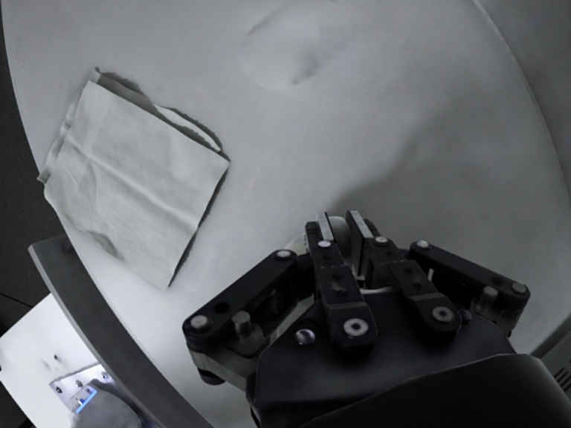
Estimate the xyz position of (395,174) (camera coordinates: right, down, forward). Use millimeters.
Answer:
(106, -37, 260)

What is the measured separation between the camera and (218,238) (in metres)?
0.27

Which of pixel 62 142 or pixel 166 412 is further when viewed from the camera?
pixel 166 412

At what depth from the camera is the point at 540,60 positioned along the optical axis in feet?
0.64

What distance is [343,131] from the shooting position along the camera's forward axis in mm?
256

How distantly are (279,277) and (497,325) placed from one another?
8.4 cm

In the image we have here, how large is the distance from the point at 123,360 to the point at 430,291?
537 mm

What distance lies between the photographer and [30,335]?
49.2cm

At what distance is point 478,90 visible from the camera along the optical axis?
0.799 feet

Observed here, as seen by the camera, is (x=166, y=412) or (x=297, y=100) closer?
(x=297, y=100)

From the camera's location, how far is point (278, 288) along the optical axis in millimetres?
110

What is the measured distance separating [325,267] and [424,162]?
0.21 metres

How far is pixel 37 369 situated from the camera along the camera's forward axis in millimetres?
508

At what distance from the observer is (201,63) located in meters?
0.25

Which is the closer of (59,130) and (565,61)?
(565,61)

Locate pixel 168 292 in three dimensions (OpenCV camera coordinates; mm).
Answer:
(-126, 85, 285)

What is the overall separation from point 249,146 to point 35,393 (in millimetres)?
1012
